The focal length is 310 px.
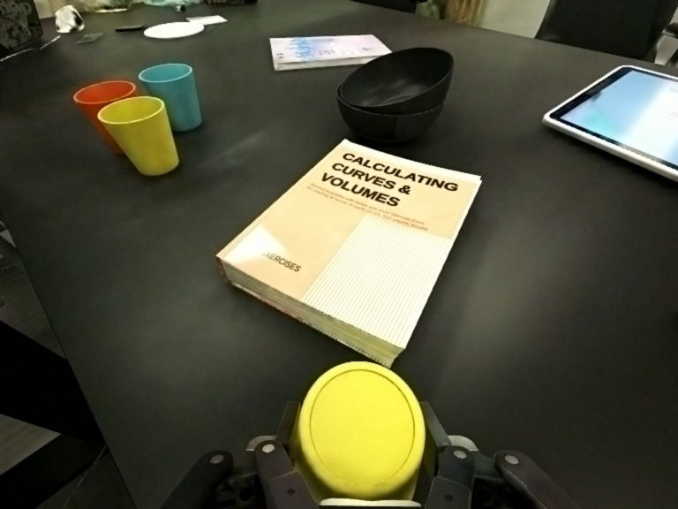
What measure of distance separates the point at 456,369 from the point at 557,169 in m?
0.361

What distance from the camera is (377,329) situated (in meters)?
0.239

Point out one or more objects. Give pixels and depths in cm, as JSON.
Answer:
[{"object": "blue cup", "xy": [184, 117], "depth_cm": 51.3}, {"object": "tablet", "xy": [631, 125], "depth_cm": 45.8}, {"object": "light purple book", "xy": [303, 46], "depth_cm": 79.4}, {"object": "black bowl", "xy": [432, 74], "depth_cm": 50.8}]

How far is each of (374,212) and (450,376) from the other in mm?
170

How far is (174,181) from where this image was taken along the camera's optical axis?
1.435 ft

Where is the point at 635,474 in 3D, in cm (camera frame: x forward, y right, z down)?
(21.1, 19.9, 14.8)

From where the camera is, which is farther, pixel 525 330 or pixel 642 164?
pixel 642 164

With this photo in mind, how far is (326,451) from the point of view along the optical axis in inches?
5.18

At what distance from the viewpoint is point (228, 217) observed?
386mm

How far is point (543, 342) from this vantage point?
0.275 metres

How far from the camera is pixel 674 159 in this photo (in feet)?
1.348

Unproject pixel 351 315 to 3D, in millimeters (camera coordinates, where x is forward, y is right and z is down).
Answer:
(248, 10, 48)

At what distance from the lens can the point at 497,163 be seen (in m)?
0.462

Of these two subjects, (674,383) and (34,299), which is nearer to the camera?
(674,383)

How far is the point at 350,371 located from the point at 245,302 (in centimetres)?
17.9

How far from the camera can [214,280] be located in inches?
12.70

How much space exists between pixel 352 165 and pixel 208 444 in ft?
1.028

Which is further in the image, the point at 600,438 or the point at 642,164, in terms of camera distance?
the point at 642,164
